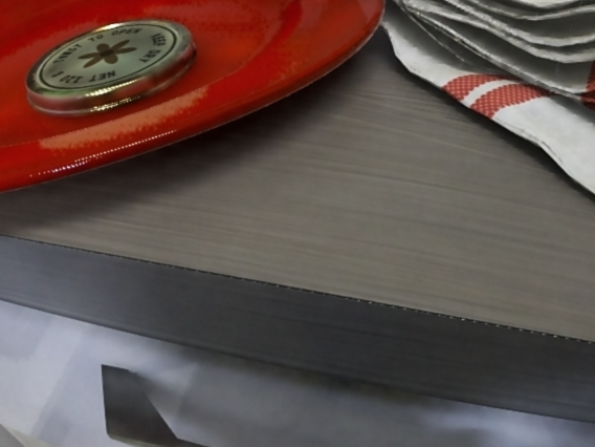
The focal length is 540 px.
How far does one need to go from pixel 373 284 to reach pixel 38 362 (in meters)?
0.18

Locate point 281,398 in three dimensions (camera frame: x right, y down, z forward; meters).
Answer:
(-0.006, 0.060, 0.178)

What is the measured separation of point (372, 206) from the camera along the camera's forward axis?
146mm

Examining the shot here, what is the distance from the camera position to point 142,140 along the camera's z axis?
13.2 cm

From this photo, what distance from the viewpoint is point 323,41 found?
178 mm

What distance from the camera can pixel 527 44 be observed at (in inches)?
6.58

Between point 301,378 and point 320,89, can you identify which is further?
point 320,89

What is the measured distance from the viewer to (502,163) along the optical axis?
15.9cm

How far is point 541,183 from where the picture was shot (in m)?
0.15

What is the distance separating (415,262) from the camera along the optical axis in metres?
0.13

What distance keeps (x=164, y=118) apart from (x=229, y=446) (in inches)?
6.04

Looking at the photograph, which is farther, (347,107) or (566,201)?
(347,107)

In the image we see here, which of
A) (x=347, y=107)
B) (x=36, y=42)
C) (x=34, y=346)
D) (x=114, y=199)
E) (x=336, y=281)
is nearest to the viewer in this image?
(x=336, y=281)

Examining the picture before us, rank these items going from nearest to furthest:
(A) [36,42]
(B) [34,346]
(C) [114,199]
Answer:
(C) [114,199], (B) [34,346], (A) [36,42]

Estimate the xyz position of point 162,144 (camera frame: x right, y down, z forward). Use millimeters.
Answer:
(-34, -21, 134)

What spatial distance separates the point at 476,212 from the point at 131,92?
0.414 ft

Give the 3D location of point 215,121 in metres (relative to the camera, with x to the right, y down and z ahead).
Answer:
(-0.021, -0.027, 0.139)

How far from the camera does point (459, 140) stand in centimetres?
16.8

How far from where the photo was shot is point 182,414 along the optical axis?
21.5 cm

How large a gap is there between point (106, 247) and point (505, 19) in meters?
0.15

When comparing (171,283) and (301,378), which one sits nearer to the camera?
(171,283)

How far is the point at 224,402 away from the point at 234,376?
0.079ft
